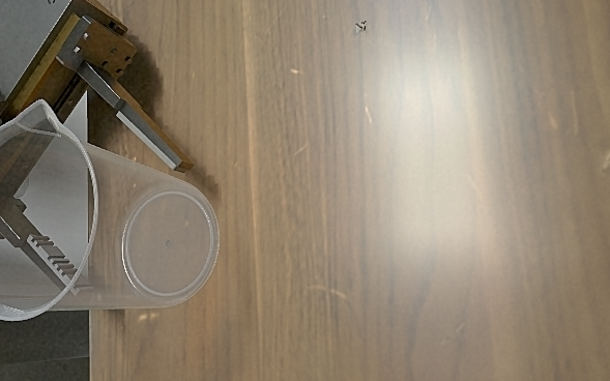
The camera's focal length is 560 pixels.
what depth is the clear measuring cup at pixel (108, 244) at Maybe 20.5cm.
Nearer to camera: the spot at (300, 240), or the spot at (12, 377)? The spot at (300, 240).
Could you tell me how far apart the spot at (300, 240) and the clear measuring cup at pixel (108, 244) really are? I'd say 9.4cm.
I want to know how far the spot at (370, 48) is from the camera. Around 27.2cm.
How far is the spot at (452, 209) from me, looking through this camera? Maybe 24.2cm.
